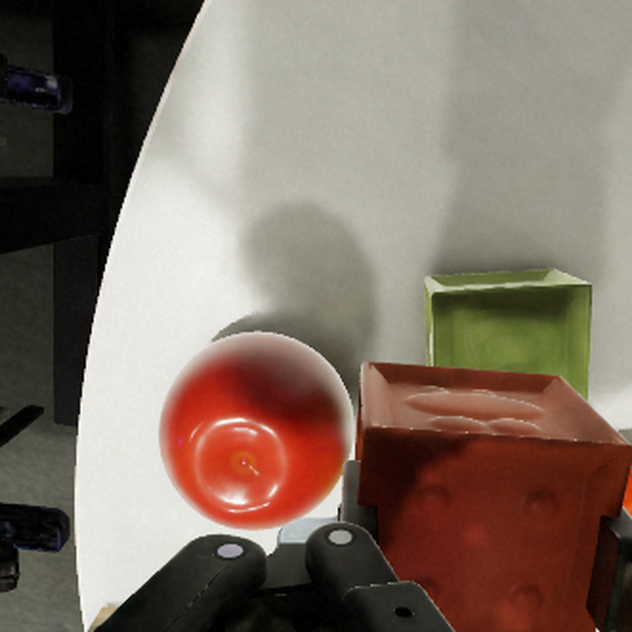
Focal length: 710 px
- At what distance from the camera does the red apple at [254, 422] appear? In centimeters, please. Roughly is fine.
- Around 24cm.
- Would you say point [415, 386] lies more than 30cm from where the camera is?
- No.
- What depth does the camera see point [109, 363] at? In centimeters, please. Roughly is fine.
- Around 31cm.
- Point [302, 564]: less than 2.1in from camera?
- No.
